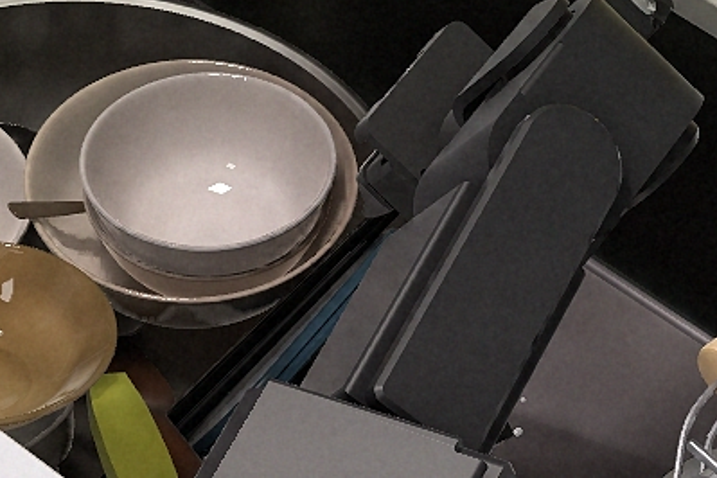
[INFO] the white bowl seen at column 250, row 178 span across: 0.1 m
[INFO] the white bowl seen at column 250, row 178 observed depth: 1.9 m
